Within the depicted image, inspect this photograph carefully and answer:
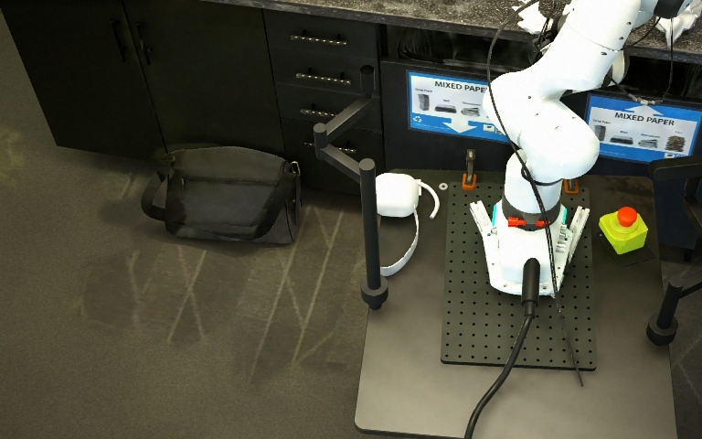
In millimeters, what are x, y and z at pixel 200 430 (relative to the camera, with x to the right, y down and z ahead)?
(-413, 579, 3059)

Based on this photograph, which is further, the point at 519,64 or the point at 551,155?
the point at 519,64

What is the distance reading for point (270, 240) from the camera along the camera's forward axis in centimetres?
343.0

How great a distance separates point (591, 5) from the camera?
1931 mm

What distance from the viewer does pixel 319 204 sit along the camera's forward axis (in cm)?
354.0

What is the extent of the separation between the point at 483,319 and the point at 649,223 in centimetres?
44.1

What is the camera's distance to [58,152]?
374.8cm

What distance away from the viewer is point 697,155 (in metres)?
2.12

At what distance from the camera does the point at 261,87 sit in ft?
10.34

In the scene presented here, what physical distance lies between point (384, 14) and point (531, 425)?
1164 mm

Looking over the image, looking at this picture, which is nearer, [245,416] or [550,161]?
[550,161]

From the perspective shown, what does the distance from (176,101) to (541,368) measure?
5.144 ft

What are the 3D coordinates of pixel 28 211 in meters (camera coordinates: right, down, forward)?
(-1.039, -0.025, 3.591)

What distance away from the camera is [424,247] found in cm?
238.1

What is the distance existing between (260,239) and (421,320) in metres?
1.25

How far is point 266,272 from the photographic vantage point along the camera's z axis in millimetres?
3384
